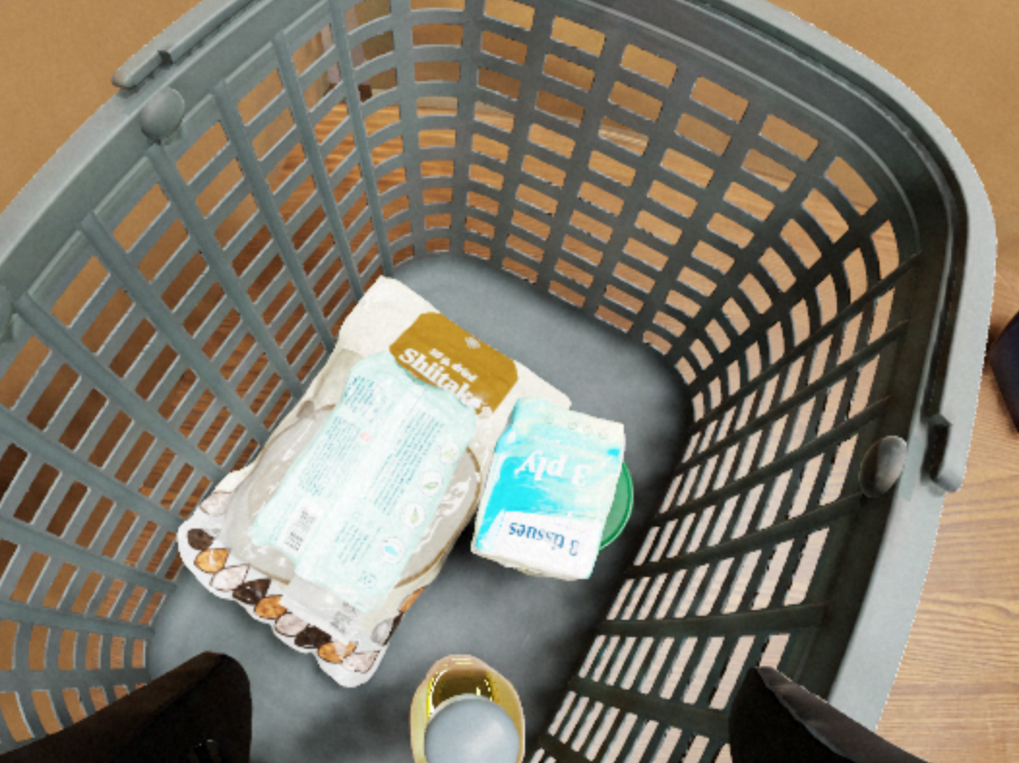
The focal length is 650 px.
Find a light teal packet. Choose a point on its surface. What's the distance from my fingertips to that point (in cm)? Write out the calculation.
Where the fingertips would meet: at (487, 704), depth ≈ 9.4 cm
Light teal packet: at (372, 461), depth ≈ 33.9 cm
Ahead = object depth − fingertip depth = 33.9 − 9.4 = 24.5 cm
Right of the fingertips ≈ -6.0 cm
Down from the fingertips ≈ -3.7 cm
Straight-line distance = √(ahead² + right² + down²) = √(24.5² + (-6.0)² + (-3.7)²) = 25.5 cm
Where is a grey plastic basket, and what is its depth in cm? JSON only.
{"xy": [322, 754], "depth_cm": 34.2}
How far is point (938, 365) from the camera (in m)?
0.160
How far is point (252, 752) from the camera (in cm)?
33.8
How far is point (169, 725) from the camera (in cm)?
6.8
